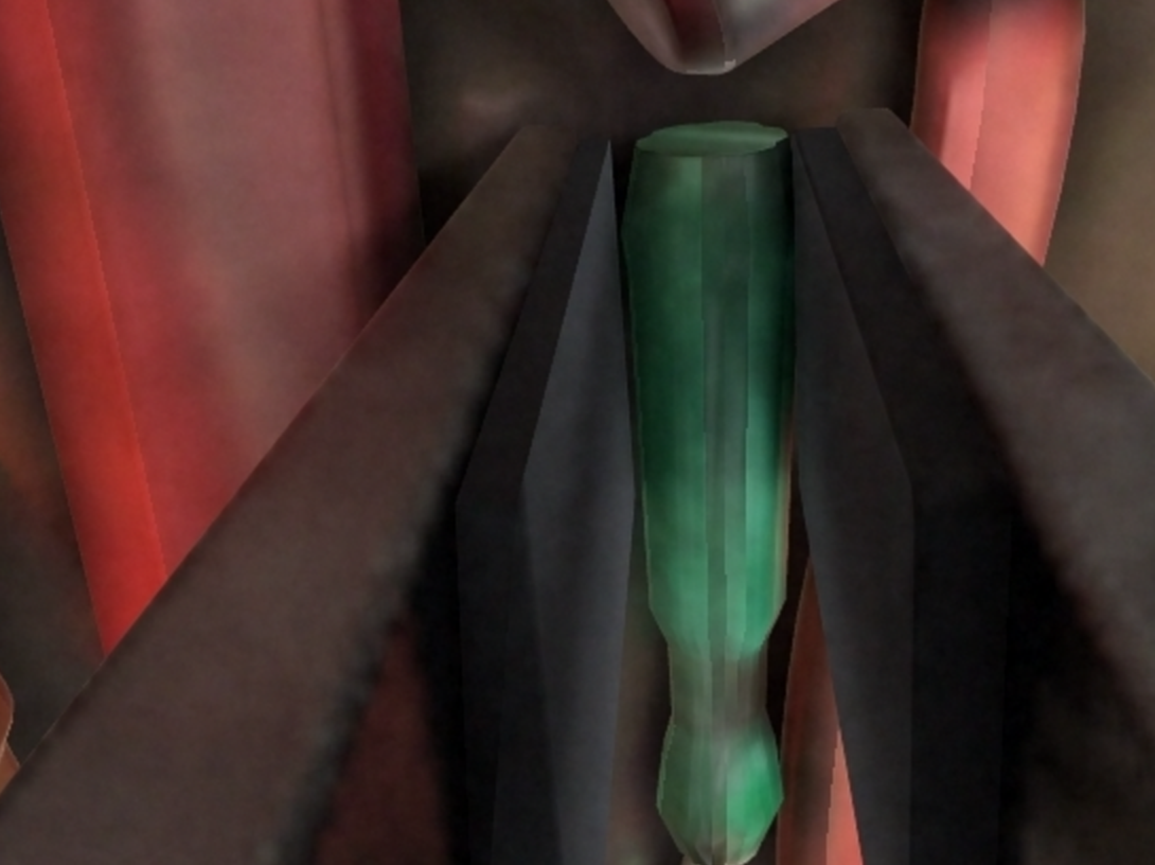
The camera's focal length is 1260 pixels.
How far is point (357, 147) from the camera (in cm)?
7.1
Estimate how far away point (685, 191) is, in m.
0.09
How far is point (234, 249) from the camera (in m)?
0.07
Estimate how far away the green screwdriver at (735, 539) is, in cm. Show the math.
Physical span ≈ 1.1 cm
Edges: (646, 541), (788, 539)
Span in pixels = √((788 - 646)² + (541 - 539)²) = 142 px
Distance from the camera = focal length · physical span / span in pixels = 1260 · 1.1 / 142 = 9.8 cm
